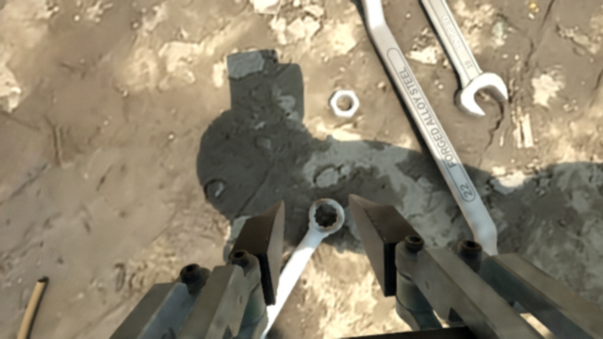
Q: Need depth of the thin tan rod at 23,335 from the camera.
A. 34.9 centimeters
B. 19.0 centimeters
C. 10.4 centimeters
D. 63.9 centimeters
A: B.
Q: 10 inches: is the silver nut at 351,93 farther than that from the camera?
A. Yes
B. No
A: B.
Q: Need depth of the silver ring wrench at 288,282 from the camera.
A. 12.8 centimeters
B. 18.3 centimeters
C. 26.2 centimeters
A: B.
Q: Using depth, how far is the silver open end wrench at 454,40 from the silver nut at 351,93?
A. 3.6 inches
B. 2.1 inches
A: A.
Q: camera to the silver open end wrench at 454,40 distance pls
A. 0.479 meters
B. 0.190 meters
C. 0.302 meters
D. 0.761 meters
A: B.
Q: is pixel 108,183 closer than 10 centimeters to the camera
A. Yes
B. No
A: B.
